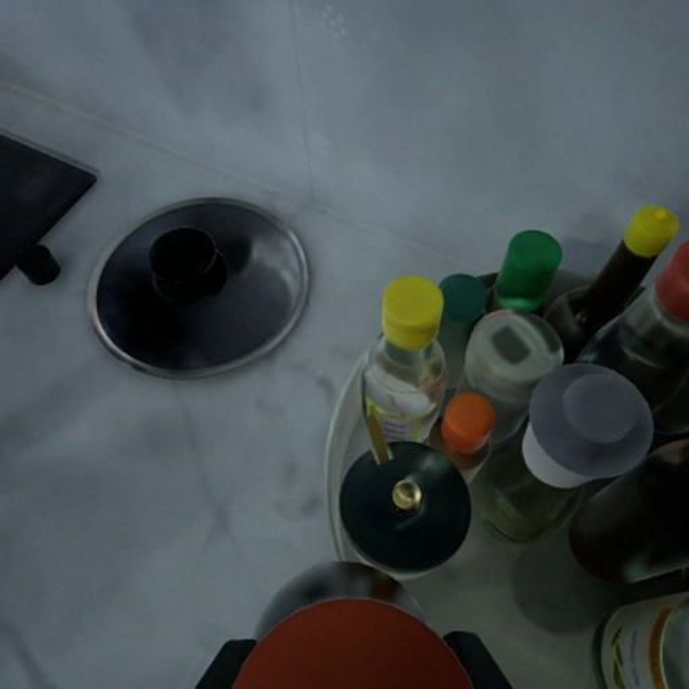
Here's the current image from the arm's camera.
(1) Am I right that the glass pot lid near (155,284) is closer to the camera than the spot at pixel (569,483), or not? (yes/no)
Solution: No
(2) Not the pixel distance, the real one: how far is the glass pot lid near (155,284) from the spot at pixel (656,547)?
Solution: The segment joining the glass pot lid near (155,284) and the spot at pixel (656,547) has a length of 40.4 centimeters.
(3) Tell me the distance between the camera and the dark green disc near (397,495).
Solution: The camera sees the dark green disc near (397,495) at a depth of 30.8 centimeters.
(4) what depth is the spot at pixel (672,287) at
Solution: The camera is separated from the spot at pixel (672,287) by 24.4 centimeters.
